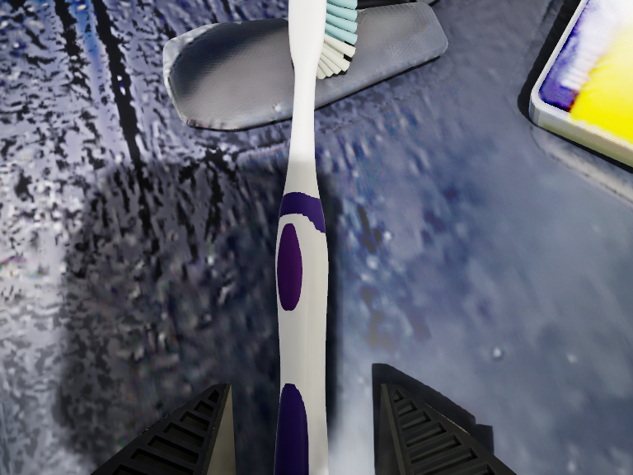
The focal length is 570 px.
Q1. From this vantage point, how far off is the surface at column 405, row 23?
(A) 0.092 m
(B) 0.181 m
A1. B

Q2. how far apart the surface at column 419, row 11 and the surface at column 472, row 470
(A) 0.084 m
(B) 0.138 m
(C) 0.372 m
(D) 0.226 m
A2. B

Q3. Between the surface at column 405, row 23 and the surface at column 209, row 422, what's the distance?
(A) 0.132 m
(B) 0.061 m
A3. A

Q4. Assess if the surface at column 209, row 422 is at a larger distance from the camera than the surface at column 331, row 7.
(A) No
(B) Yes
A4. A

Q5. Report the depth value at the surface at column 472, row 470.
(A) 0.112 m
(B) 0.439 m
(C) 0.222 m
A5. A

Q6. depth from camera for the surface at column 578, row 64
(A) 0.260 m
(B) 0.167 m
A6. B

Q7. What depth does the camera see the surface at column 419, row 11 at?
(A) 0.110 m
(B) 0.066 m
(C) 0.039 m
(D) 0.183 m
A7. D

